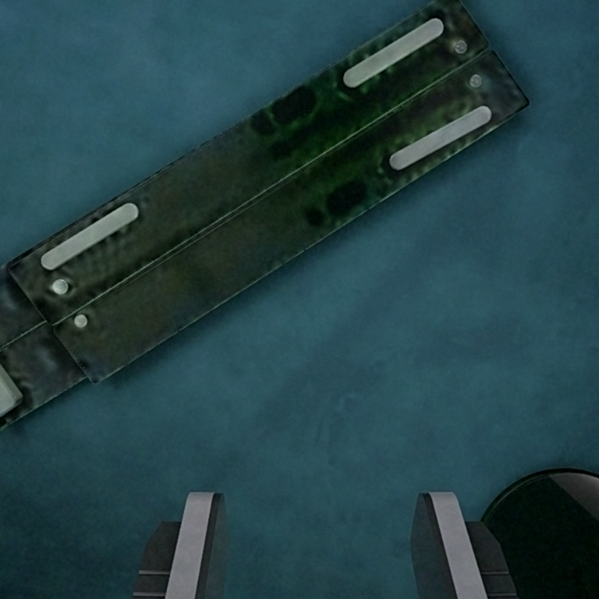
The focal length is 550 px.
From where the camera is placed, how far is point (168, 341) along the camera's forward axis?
252mm

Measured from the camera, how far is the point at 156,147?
0.242m

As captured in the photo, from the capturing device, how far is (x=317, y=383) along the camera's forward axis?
25.7 centimetres

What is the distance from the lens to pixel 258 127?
228mm

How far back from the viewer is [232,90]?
24.1 cm

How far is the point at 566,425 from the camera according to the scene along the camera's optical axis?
0.263 meters

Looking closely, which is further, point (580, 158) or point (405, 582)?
point (405, 582)

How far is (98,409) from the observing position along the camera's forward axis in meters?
0.254

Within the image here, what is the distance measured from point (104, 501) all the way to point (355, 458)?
11.9 cm

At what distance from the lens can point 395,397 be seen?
0.259 meters

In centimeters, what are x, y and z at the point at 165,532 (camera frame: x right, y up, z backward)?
(-2.6, -4.6, -10.9)

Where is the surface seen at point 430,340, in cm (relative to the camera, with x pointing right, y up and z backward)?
(6.0, -1.9, -25.6)

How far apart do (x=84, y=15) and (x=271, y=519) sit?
0.240 meters

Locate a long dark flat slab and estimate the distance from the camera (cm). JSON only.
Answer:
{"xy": [260, 217], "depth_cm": 23.2}

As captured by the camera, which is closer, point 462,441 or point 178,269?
point 178,269

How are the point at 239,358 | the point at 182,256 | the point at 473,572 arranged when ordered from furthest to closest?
1. the point at 239,358
2. the point at 182,256
3. the point at 473,572

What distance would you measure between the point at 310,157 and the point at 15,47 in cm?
13.4

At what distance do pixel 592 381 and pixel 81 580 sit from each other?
0.260 meters
